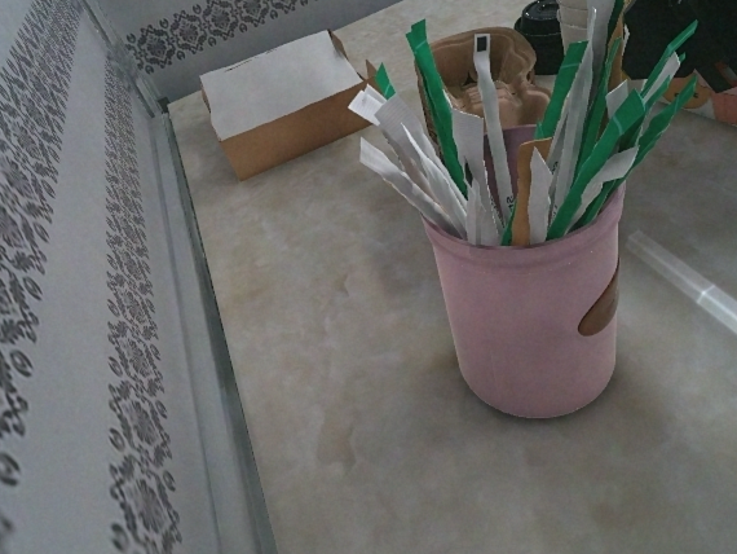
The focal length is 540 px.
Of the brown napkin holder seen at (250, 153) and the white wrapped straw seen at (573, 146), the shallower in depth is the white wrapped straw.
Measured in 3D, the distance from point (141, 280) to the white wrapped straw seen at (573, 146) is 38.4 centimetres.
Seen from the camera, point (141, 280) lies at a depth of 48.9 centimetres.
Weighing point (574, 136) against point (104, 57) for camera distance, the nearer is point (574, 136).
